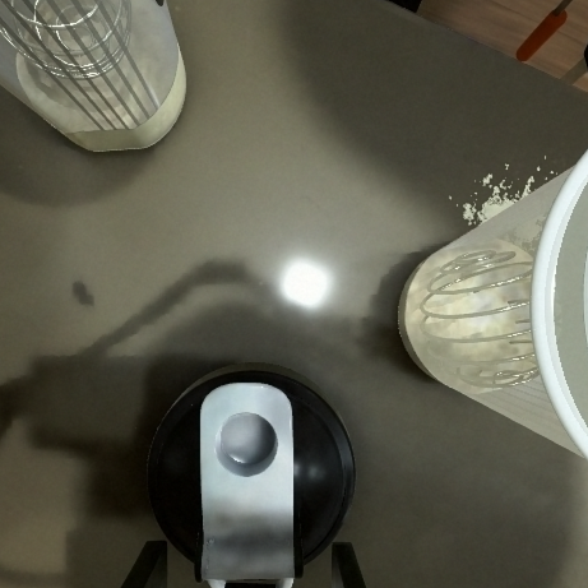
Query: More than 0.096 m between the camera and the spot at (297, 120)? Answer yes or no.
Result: yes
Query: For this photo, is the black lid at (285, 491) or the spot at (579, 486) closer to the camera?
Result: The black lid at (285, 491) sits closer.
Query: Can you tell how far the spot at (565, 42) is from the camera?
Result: Somewhere near 1.227 m.
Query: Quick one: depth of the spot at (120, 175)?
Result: About 0.185 m from the camera.
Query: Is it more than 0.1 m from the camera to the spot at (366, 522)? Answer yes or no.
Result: yes
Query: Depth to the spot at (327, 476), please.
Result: 0.152 m.
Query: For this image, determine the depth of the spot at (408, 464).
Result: Roughly 0.182 m from the viewpoint.
